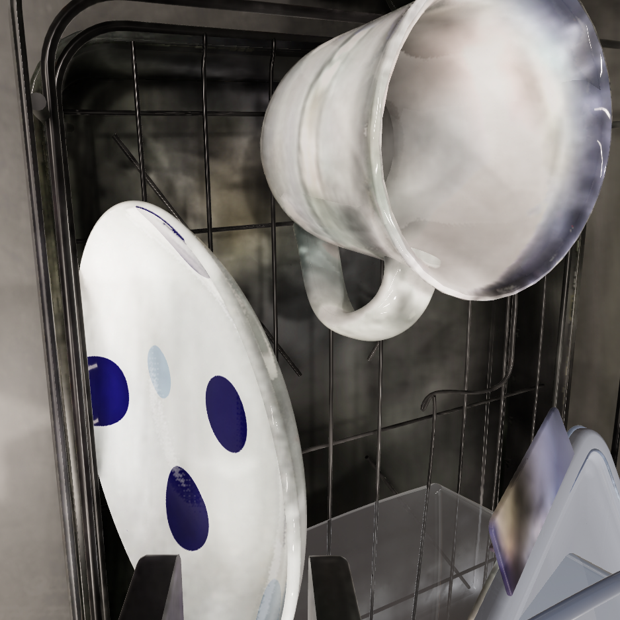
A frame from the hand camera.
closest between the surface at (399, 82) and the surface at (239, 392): surface at (239, 392)
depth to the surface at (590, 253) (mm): 360
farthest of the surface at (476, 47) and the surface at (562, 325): surface at (562, 325)
